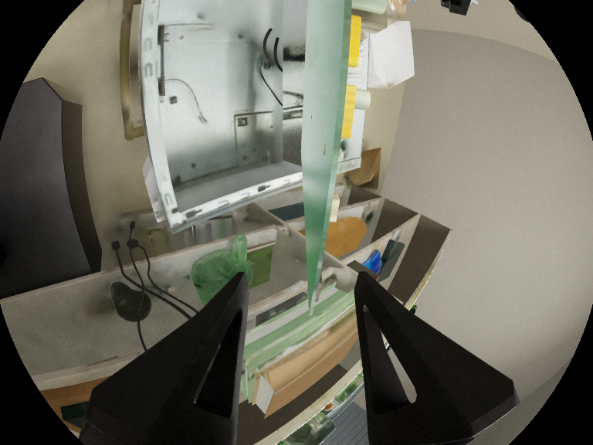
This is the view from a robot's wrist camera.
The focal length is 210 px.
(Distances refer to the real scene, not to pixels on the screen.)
Measure how far the point at (x=282, y=308) and the point at (x=203, y=56) are from each other. Answer in a sentence.
=> The vector from the point at (x=282, y=308) to the point at (x=203, y=56) has a length of 0.493m.
I'm trying to tell which is farther from the camera, the point at (x=282, y=308) or the point at (x=147, y=86). Answer in a sentence.
=> Between the point at (x=282, y=308) and the point at (x=147, y=86), the object deeper in the scene is the point at (x=282, y=308).
is the point at (x=387, y=305) closer than 0.03m to the camera
Yes or no?
=> No
Identify the one closer to the camera: the point at (x=203, y=56) or the point at (x=319, y=265). Answer in a sentence.
=> When the point at (x=203, y=56) and the point at (x=319, y=265) are compared by distance to the camera, the closer is the point at (x=319, y=265).
Tell me the distance from the viewpoint to the point at (x=138, y=387). Answer in a sentence.
=> The distance between the lens and the point at (x=138, y=387) is 0.026m.
What's the depth to the point at (x=364, y=84)? Answer in a sentence.
=> The point at (x=364, y=84) appears at a camera distance of 0.315m.
What's the distance between the point at (x=147, y=86) and the point at (x=387, y=305)? Answer in a sentence.
=> distance from the point at (x=147, y=86) to the point at (x=387, y=305) is roughly 0.228m
